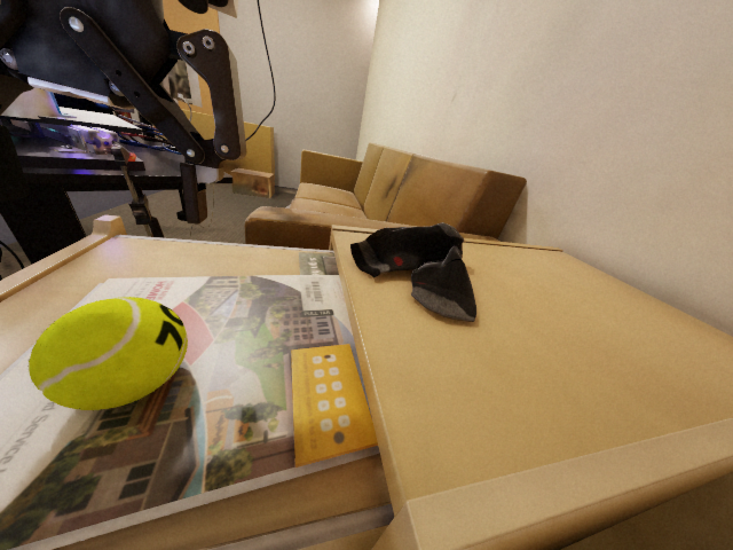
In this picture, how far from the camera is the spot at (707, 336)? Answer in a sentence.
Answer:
The camera sees the spot at (707, 336) at a depth of 315 mm.
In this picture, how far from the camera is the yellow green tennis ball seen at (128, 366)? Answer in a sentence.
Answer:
The camera sees the yellow green tennis ball seen at (128, 366) at a depth of 128 mm.
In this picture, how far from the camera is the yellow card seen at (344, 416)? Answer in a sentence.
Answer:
The camera sees the yellow card seen at (344, 416) at a depth of 165 mm.
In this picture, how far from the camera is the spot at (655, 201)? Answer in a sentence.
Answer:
The camera sees the spot at (655, 201) at a depth of 411 mm.
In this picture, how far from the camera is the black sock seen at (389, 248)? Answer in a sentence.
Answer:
The camera sees the black sock seen at (389, 248) at a depth of 326 mm.
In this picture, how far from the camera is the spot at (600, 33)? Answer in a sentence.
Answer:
The camera sees the spot at (600, 33) at a depth of 511 mm.
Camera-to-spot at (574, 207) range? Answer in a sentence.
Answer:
The distance between the lens and the spot at (574, 207) is 539 mm.
